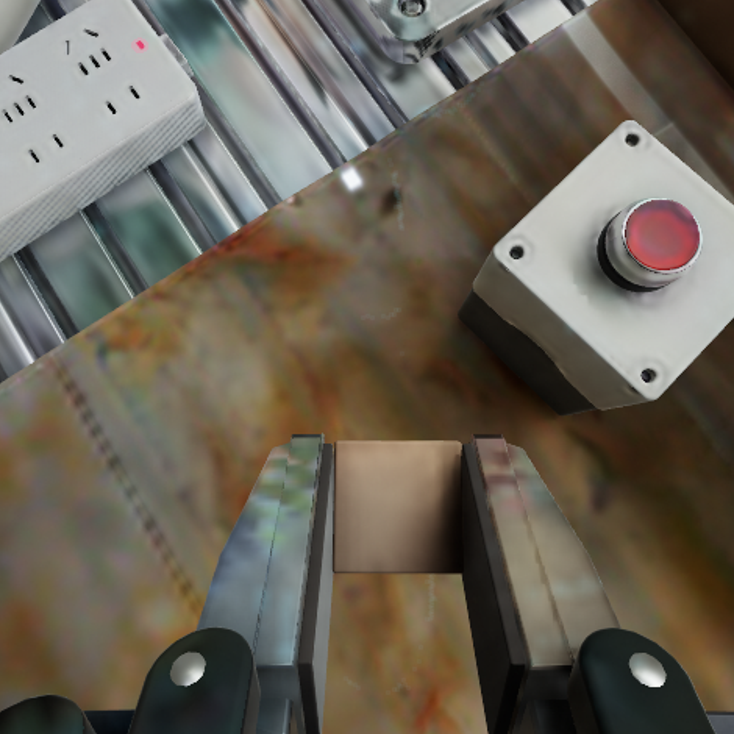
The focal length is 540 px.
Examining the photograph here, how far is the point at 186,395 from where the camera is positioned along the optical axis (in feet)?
0.85

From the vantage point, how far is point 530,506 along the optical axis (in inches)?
2.77

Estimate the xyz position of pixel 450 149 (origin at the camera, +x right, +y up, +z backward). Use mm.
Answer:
(44, 114, -279)

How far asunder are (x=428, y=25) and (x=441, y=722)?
0.33 m

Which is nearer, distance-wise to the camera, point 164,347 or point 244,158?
point 164,347

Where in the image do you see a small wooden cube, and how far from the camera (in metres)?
(375,494), 0.081 metres

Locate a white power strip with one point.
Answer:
[81, 81]

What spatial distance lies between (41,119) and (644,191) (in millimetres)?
264

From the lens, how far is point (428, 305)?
266mm

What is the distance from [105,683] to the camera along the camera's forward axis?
0.24 m

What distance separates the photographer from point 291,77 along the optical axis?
28.8cm

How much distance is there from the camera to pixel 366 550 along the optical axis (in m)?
0.08

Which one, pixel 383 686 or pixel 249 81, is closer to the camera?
pixel 383 686

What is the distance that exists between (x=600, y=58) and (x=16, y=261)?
324 mm

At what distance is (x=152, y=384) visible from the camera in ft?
0.86

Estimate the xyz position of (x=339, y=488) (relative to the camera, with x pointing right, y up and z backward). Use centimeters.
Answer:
(-0.4, -1.8, -8.1)

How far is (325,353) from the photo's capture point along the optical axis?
0.26m

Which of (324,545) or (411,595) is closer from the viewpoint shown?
(324,545)

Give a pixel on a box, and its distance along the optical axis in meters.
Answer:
(673, 270), 0.165 meters

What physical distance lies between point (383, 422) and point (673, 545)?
5.71 inches
